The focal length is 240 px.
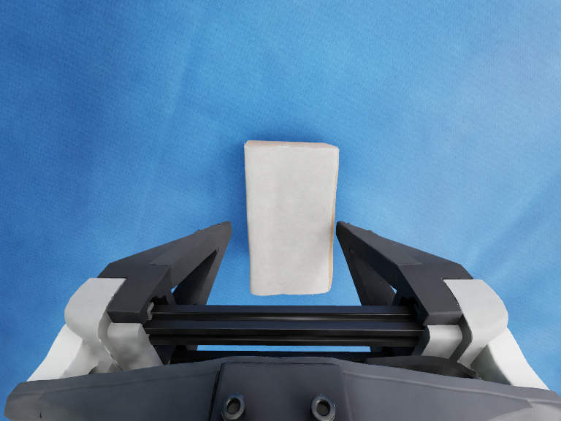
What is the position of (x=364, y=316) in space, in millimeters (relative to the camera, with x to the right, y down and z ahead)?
(31, 39, 90)

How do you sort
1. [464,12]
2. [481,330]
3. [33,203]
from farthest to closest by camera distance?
1. [33,203]
2. [464,12]
3. [481,330]

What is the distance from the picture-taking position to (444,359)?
7.7cm

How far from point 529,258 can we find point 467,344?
0.201m

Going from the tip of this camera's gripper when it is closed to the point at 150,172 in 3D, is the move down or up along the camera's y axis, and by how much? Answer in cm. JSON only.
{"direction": "up", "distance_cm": 4.2}

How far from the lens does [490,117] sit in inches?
6.72

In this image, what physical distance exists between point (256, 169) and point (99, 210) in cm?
14.5

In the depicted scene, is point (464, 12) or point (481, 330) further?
point (464, 12)

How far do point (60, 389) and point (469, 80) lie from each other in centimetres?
24.8

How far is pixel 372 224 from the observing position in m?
0.200

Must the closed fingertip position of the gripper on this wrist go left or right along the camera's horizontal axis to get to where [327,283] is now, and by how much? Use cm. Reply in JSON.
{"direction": "right", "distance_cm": 3.2}

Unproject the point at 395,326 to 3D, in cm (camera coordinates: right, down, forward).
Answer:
(3.9, 4.0, 8.4)

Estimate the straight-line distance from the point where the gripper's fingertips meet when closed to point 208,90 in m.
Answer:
0.108

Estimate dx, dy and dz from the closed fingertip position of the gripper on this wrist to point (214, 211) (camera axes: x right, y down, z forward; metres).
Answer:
(-0.056, -0.012, 0.033)

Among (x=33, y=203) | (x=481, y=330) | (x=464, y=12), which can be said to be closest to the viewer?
(x=481, y=330)

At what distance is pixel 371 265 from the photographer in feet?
0.381

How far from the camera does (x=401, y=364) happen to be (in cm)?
7.5

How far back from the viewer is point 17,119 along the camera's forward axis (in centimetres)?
17.7

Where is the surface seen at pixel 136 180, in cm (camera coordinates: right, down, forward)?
(-11.2, -2.3, 19.1)

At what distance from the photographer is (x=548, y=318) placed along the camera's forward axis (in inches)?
9.00

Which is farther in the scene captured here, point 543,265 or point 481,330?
point 543,265

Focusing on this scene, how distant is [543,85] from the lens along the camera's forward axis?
6.44 inches

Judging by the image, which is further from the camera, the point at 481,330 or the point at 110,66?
the point at 110,66

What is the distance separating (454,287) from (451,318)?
1.1 cm

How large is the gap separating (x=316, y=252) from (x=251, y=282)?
0.166ft

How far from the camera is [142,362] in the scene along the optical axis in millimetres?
91

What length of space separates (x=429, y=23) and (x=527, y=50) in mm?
67
